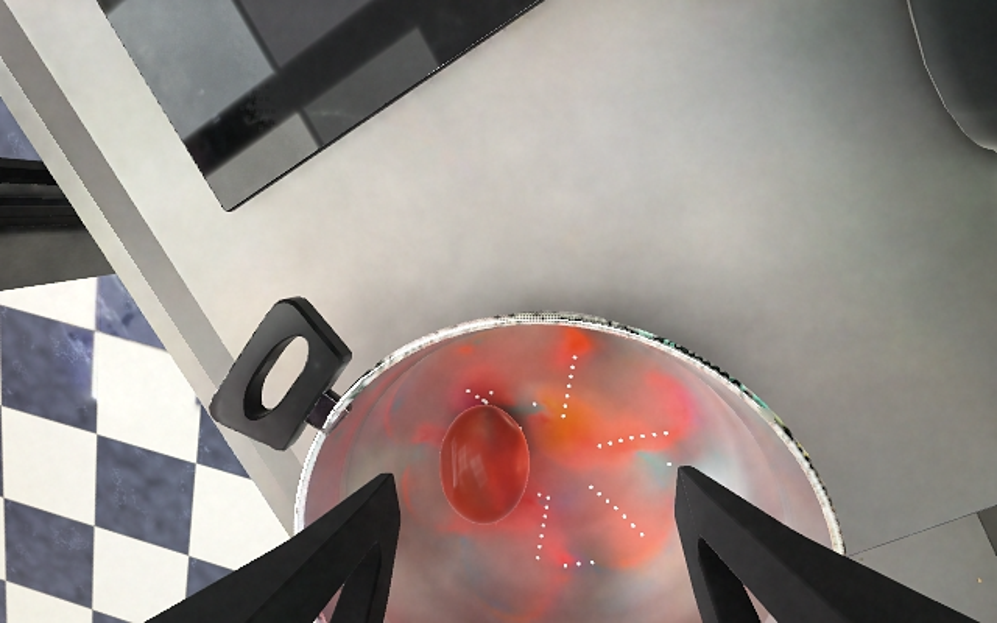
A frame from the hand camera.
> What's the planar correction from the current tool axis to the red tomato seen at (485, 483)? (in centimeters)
2.1 cm to the left, then 10.7 cm down
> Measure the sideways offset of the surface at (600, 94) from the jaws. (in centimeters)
4.4 cm to the right
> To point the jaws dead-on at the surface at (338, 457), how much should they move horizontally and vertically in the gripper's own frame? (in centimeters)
9.2 cm to the left, then 7.7 cm down
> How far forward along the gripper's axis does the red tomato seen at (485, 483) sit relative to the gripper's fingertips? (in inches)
~4.9 in
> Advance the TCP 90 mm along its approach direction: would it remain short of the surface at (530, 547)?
Yes
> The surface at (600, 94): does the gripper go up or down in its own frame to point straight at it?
Up
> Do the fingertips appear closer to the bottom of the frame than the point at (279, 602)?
No
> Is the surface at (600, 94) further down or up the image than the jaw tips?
Up
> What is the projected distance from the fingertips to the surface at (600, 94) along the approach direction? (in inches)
~9.4 in
